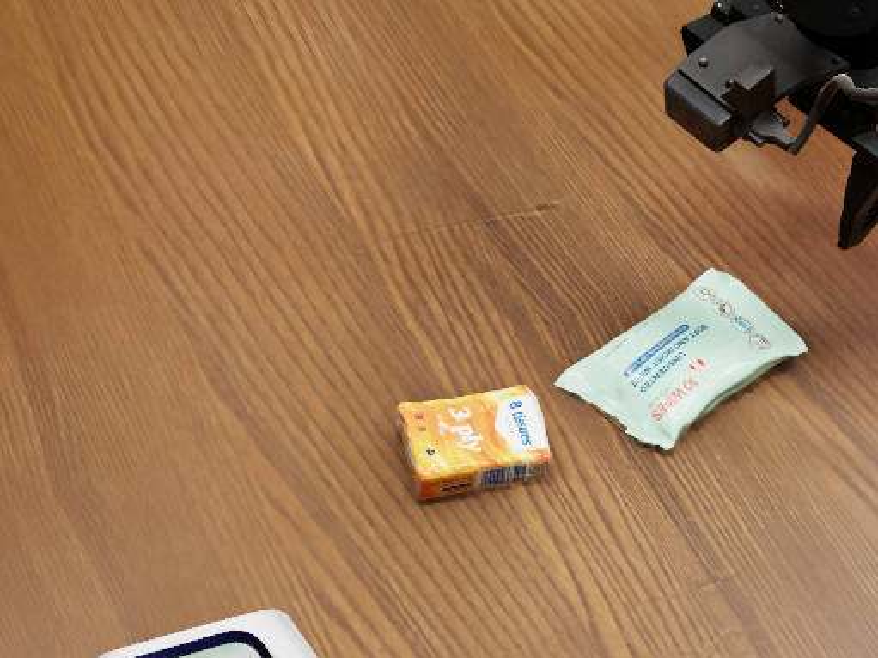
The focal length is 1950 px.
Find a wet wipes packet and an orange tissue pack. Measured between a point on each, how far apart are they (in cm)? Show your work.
Wet wipes packet: at (698, 373), depth ≈ 109.3 cm
Orange tissue pack: at (432, 444), depth ≈ 104.7 cm
Difference across the image ≈ 15.1 cm
Depth difference = 109.3 - 104.7 = 4.6 cm
Straight-line distance = √(difference across the image² + depth difference²) = √(15.1² + 4.6²) = 15.8 cm
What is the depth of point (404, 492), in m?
1.056
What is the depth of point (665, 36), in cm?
130.5
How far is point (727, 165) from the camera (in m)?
1.229
